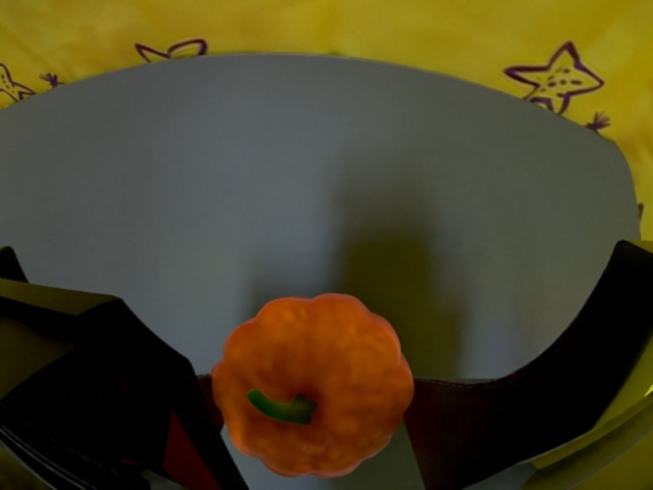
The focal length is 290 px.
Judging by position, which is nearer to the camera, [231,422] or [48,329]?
[48,329]

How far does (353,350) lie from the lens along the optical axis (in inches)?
3.43

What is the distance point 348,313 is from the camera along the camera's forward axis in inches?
3.75

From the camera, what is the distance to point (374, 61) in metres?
0.183

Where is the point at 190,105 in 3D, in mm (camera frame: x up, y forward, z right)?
(102, 178, -100)

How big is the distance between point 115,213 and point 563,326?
33.8 cm

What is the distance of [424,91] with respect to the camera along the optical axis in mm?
180

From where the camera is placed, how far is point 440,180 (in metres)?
0.170

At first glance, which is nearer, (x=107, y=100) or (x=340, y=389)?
(x=340, y=389)

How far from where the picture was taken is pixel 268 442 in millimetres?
84

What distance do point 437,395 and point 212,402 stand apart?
82 mm

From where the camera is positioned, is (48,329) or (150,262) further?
(150,262)

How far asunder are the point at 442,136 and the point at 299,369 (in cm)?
16.8

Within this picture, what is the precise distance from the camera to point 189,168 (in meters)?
0.171

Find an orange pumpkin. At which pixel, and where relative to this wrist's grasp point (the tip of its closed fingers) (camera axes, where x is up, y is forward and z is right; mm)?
(310, 370), offset (15, -28, 0)

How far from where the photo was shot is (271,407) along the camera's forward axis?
0.240 ft

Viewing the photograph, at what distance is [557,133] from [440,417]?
246 millimetres

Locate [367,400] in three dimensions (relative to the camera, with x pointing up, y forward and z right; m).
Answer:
(-0.050, 0.082, 0.013)
